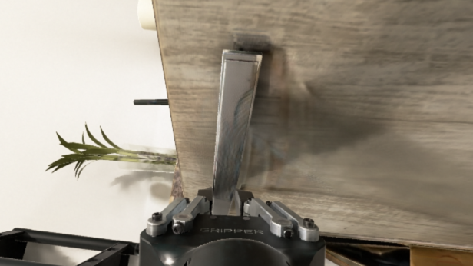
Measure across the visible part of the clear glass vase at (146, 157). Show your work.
Physical span: about 7.2 cm
Edges: (146, 170), (148, 145)
Apparent span = sqrt((148 - 146)^2 + (170 - 145)^2) = 25 px
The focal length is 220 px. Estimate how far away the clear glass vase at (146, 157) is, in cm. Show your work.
Distance = focal length * physical span / apparent span = 220 * 7.2 / 25 = 63.4 cm
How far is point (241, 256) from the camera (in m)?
0.074
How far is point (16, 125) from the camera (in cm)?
79.6
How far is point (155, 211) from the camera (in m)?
0.721
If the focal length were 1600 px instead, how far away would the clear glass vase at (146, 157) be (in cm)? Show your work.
Distance = focal length * physical span / apparent span = 1600 * 7.2 / 25 = 460.8 cm
